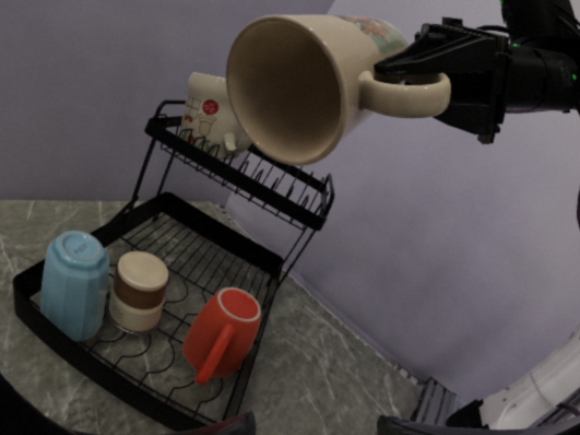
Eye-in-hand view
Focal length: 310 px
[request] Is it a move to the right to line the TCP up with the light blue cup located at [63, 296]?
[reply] No.
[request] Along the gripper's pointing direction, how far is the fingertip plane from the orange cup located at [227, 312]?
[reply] That'd be 21.6 cm.
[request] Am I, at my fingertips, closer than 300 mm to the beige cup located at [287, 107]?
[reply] Yes.
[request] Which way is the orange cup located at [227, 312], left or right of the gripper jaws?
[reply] Easy: left.
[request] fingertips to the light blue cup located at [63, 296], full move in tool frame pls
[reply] In the gripper's own frame, the offset from the fingertips to the light blue cup located at [63, 296] is 24.2 cm left, 5.0 cm down and 13.9 cm forward.
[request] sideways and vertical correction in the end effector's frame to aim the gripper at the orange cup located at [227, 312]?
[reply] In the tool frame, pointing the fingers straight at the orange cup located at [227, 312] calls for a shift of 8.6 cm left and 8.9 cm down.
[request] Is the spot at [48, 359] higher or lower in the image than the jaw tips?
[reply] In the image, the spot at [48, 359] appears higher than the jaw tips.
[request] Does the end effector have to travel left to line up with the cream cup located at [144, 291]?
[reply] Yes.
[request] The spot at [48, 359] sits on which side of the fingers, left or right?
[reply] Left, no doubt.
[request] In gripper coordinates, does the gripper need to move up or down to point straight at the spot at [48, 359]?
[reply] To aim directly at the spot at [48, 359], the end effector must shift, in its own frame, down.
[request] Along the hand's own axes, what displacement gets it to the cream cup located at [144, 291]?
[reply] Move the gripper 18.2 cm left, 6.8 cm down and 21.0 cm forward.
